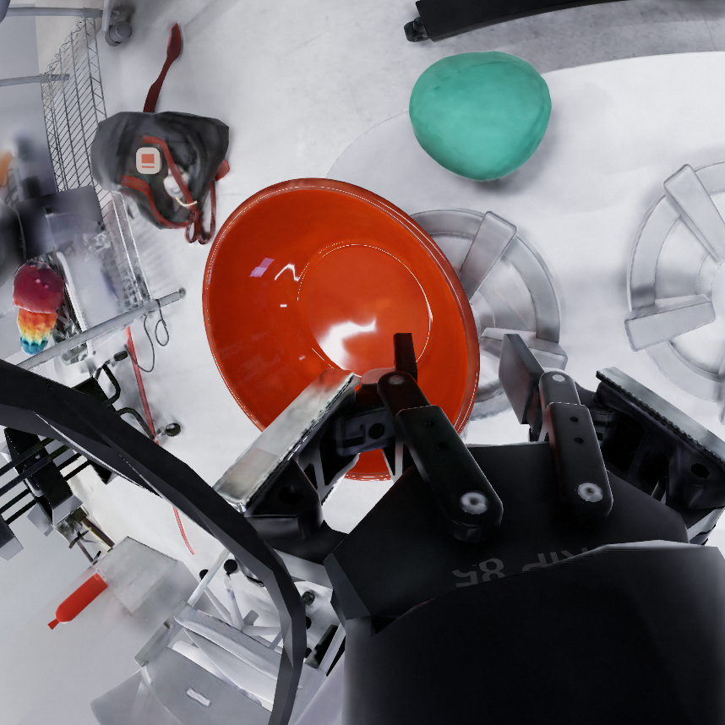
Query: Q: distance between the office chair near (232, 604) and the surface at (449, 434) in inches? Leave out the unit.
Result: 74.5
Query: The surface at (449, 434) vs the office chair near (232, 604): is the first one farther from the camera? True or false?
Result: False.
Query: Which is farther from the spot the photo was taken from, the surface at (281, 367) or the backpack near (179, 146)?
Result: backpack near (179, 146)
